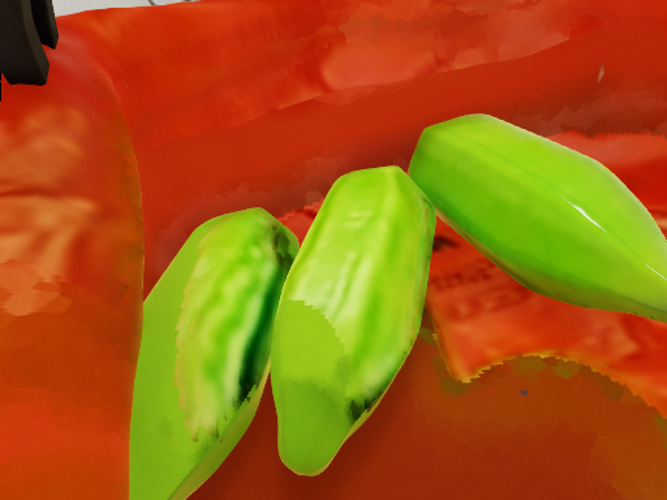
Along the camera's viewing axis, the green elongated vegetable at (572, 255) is 129 mm out.
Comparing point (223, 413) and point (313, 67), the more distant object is point (313, 67).
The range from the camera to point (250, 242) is 160 mm.
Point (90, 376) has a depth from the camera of 62 mm.
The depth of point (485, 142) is 165 mm.
